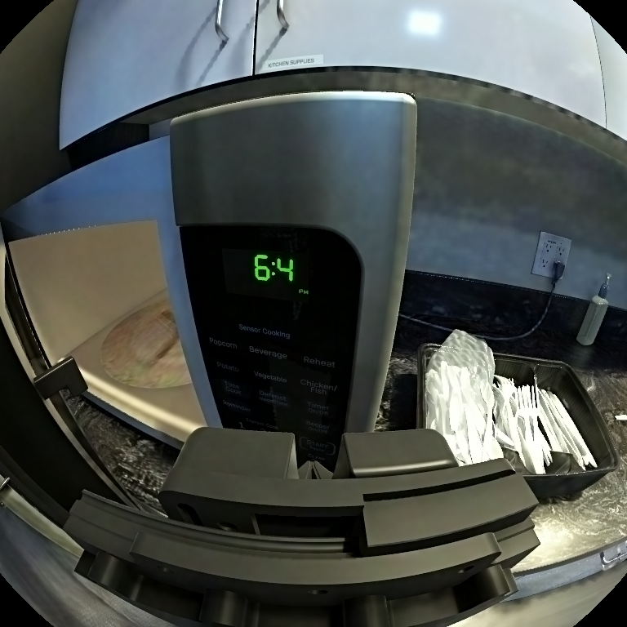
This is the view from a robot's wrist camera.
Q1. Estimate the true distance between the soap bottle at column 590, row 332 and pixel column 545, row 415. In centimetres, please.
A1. about 44.3 centimetres

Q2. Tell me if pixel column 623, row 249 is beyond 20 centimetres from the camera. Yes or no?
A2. yes

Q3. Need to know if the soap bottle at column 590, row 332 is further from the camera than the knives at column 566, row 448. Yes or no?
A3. yes

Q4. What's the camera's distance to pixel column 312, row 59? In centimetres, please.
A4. about 23.6 centimetres

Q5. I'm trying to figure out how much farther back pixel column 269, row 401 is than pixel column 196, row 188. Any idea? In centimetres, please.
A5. about 4.8 centimetres

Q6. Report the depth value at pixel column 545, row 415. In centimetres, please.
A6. about 30.9 centimetres

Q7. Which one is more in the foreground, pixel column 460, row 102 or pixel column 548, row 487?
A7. pixel column 548, row 487

